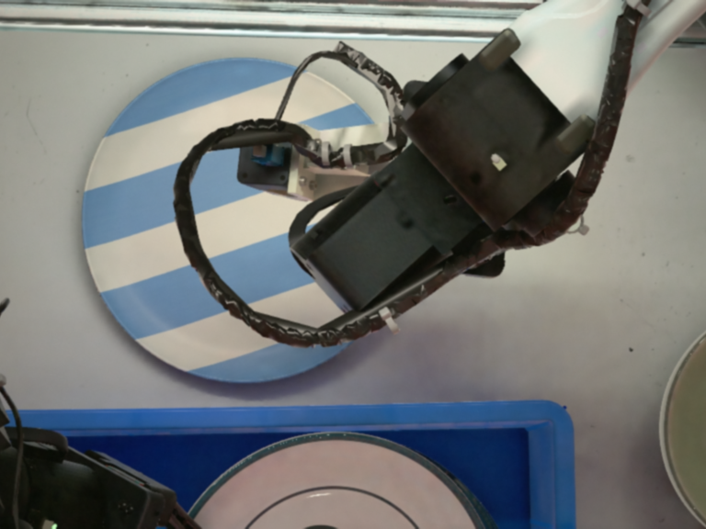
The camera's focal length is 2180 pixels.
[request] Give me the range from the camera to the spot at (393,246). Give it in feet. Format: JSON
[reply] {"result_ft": 3.4}
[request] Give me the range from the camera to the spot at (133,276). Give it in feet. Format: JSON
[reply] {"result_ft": 4.4}
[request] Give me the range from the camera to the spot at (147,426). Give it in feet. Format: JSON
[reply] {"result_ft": 4.1}
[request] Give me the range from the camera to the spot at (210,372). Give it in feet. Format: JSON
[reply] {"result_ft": 4.4}
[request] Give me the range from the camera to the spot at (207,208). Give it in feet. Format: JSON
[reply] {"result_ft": 4.4}
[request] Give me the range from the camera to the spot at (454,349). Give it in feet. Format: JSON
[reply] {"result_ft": 4.5}
